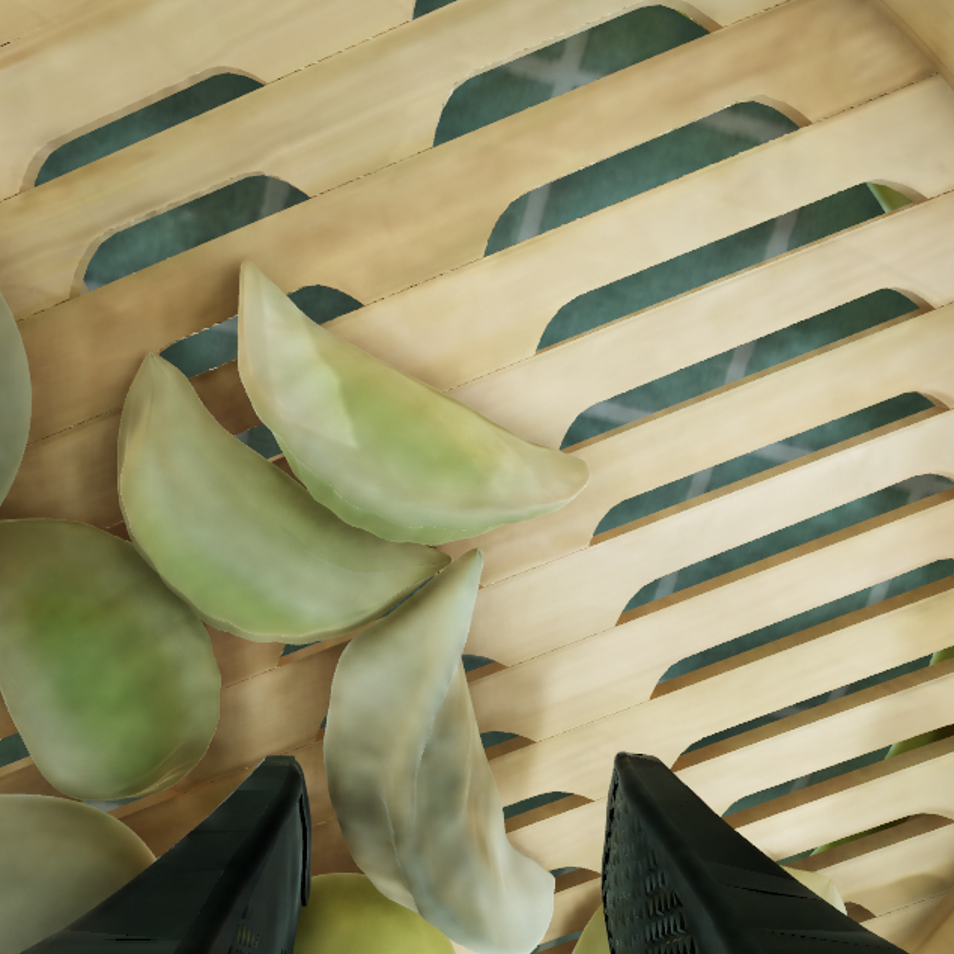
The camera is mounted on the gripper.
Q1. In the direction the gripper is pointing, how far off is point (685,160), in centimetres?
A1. approx. 4.2 centimetres

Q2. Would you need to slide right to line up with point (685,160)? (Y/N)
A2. Y

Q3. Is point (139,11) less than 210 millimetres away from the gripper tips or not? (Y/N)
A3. Y

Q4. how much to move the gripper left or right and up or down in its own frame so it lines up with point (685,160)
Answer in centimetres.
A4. 3.7 centimetres to the right, then 8.8 centimetres up

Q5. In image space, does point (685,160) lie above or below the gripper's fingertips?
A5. above

